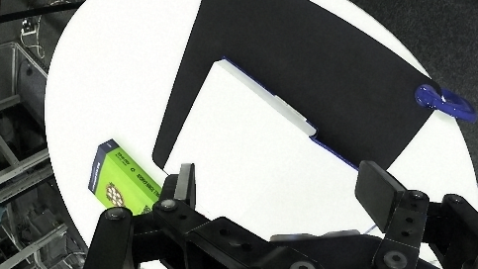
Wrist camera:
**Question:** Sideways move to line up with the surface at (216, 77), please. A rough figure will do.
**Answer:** Relative to the jaws, the side-to-side position of the surface at (216, 77) is 0.03 metres to the left.

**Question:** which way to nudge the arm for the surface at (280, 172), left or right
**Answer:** The surface at (280, 172) is positioned to the gripper's right.

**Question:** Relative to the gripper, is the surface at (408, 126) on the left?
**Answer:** no

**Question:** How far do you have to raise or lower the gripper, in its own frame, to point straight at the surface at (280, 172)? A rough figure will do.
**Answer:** To line the gripper up with the surface at (280, 172) in its own frame, it must move 0.13 metres down.

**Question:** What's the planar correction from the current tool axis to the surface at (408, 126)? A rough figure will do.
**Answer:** The alignment correction needed for the surface at (408, 126) in gripper coordinates is 0.23 metres to the right and 0.03 metres down.

